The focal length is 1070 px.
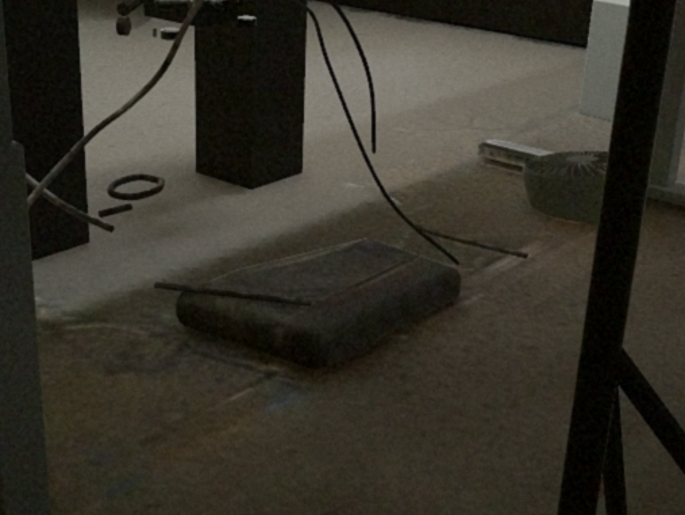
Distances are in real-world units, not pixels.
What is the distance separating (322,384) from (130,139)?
3.481 feet

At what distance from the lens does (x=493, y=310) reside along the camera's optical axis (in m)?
1.475

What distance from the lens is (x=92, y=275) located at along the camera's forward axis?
1528mm

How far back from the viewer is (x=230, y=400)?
1.217 metres

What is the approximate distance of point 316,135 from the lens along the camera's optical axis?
2.249m

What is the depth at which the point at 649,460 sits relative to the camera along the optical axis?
3.733ft

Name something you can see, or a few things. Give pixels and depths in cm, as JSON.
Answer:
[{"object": "dark grey bag", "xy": [377, 277], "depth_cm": 143.2}]

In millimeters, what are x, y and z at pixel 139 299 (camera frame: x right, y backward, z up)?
(-277, -1459, -57)

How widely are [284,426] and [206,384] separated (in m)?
0.129

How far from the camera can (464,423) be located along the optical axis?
1.191 m

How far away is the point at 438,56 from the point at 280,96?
1287 mm

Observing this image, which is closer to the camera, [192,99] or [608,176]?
[608,176]

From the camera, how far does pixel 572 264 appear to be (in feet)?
5.396

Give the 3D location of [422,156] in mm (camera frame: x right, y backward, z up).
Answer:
(161, -2146, 204)

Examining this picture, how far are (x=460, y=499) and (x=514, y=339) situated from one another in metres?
0.376

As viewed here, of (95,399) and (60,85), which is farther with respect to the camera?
(60,85)

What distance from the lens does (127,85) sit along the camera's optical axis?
2583 millimetres

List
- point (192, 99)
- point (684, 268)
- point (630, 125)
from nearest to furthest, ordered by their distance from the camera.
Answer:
point (630, 125) < point (684, 268) < point (192, 99)
